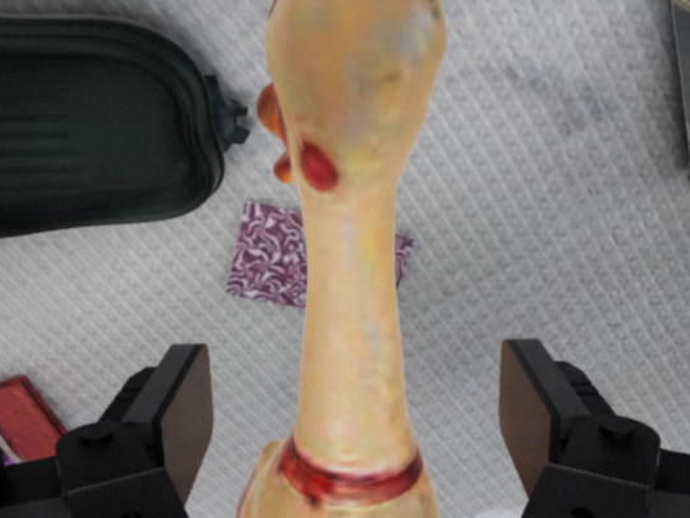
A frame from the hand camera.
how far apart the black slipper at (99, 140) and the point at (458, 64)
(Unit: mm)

From the black slipper at (99, 140) to the point at (458, 64) it is 163 mm.

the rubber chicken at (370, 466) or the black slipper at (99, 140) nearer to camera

Between the black slipper at (99, 140) and the rubber chicken at (370, 466), the nearer to the camera turns out to be the rubber chicken.

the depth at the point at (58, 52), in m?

The estimated depth of the point at (58, 52) from the camera is 0.295 m.

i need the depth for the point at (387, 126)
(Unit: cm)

The depth of the point at (387, 126) is 16.4 cm.

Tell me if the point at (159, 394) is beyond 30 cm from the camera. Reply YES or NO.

NO

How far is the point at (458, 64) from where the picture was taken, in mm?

The point at (458, 64) appears at a camera distance of 320 mm.

